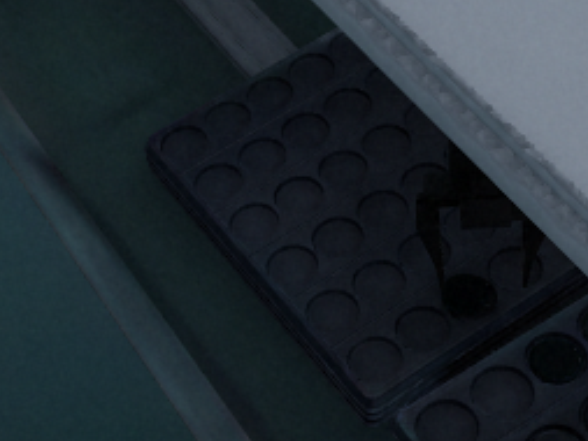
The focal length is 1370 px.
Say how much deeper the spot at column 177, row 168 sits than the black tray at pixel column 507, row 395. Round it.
About 31cm
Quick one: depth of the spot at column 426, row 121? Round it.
About 144cm
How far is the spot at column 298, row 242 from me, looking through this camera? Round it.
About 135cm
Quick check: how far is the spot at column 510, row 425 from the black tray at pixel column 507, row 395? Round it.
About 3cm
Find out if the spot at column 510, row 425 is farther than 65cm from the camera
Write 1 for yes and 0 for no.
1
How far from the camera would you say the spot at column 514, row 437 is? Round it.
About 109cm
